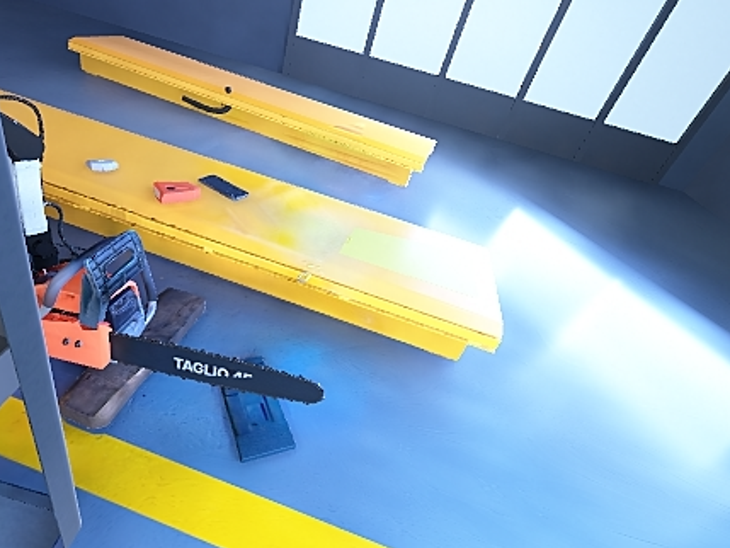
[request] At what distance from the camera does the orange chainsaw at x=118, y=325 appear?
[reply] Estimated at 806mm.
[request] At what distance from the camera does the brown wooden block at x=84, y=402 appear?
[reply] Estimated at 762mm.
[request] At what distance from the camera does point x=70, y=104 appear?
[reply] Estimated at 1959mm.
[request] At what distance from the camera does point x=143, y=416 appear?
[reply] Estimated at 825mm.
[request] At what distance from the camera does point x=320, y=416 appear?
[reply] Estimated at 974mm.
